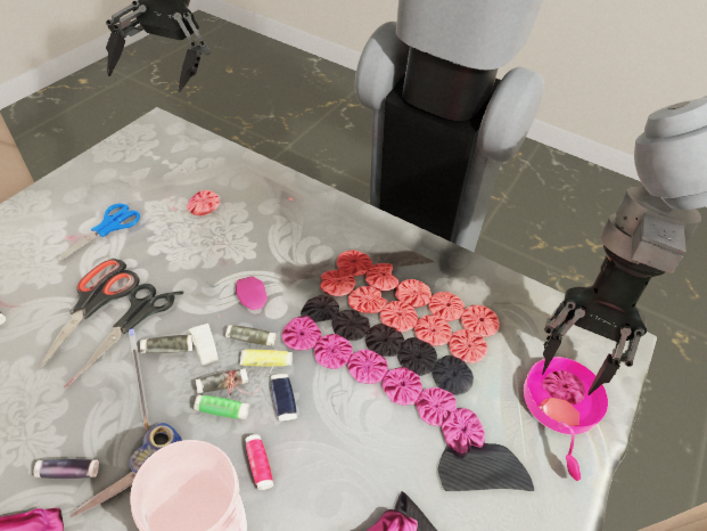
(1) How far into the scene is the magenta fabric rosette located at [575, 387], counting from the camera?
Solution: 74 cm
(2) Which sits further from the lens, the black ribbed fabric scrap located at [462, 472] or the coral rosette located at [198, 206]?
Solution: The coral rosette
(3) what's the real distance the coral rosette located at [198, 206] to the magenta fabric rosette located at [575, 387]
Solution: 58 cm
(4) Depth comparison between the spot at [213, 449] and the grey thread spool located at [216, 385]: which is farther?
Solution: The grey thread spool located at [216, 385]
